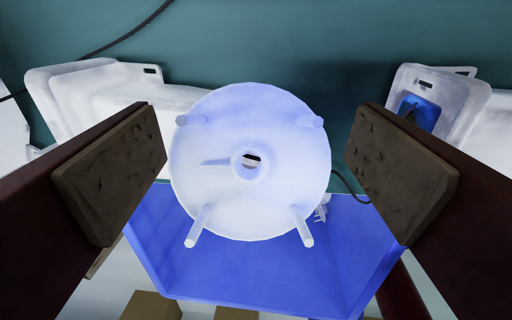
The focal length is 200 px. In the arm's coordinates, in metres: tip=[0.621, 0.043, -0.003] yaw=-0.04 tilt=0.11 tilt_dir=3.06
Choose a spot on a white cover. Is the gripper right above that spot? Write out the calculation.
White cover: pixel (202, 182)
Going straight down, the gripper lands at: (263, 104)
Offset right in the picture: about -0.032 m
Offset up in the picture: about -0.039 m
Picture right, in the arm's axes = (cos(yaw), sin(yaw)) = (cos(-0.04), sin(-0.04)) = (0.999, -0.040)
Picture up, in the arm's axes = (-sin(yaw), cos(yaw)) = (0.040, 0.999)
Move = offset right * picture right + offset up * picture up = -0.032 * (0.999, -0.040) + (-0.039) * (0.040, 0.999) = (-0.034, -0.038) m
Target = tip + move = (0.621, 0.043) + (-0.034, -0.038) = (0.587, 0.005) m
Distance to move = sqrt((-0.034)^2 + (-0.038)^2) = 0.051 m
Lined up (within 0.02 m)? 0.051 >= 0.02, so no
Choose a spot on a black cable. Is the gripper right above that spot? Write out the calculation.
Black cable: pixel (170, 1)
Going straight down, the gripper lands at: (263, 104)
Offset right in the picture: about -0.066 m
Offset up in the picture: about 0.046 m
Picture right, in the arm's axes = (cos(yaw), sin(yaw)) = (cos(-0.04), sin(-0.04)) = (0.999, -0.040)
Picture up, in the arm's axes = (-sin(yaw), cos(yaw)) = (0.040, 0.999)
Move = offset right * picture right + offset up * picture up = -0.066 * (0.999, -0.040) + 0.046 * (0.040, 0.999) = (-0.064, 0.049) m
Target = tip + move = (0.621, 0.043) + (-0.064, 0.049) = (0.557, 0.092) m
Distance to move = sqrt((-0.064)^2 + 0.049^2) = 0.081 m
Lined up (within 0.02 m)? 0.081 >= 0.02, so no
